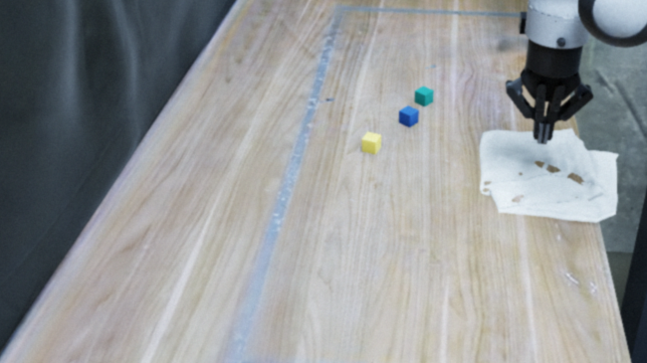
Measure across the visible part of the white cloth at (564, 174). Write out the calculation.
Physical size ~ 21.5 cm
Endpoints: (480, 173), (616, 176)
Apparent size = sqrt((616 - 480)**2 + (176 - 173)**2) = 136 px
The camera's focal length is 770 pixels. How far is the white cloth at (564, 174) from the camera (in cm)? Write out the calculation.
Depth = focal length * physical size / apparent size = 770 * 21.5 / 136 = 121.7 cm
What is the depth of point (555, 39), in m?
1.031
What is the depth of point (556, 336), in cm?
93.6
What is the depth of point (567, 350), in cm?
91.7
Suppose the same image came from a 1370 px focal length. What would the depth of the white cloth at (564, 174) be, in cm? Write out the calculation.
Depth = focal length * physical size / apparent size = 1370 * 21.5 / 136 = 216.6 cm
